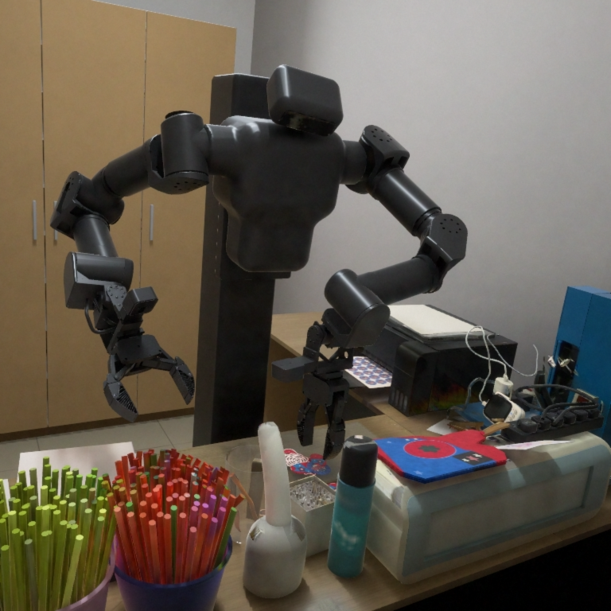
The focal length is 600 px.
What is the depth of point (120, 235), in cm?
266.6
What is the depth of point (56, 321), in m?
2.632
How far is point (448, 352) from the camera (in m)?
1.530
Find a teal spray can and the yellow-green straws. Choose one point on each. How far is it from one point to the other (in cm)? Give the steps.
Teal spray can: at (355, 542), depth: about 92.3 cm
Yellow-green straws: at (16, 555), depth: about 65.7 cm
Gap in the image plane: about 40.1 cm
Depth gap = 92.3 - 65.7 = 26.6 cm
Straight-line distance = sqrt(gap in the image plane^2 + depth gap^2) = sqrt(40.1^2 + 26.6^2) = 48.1 cm
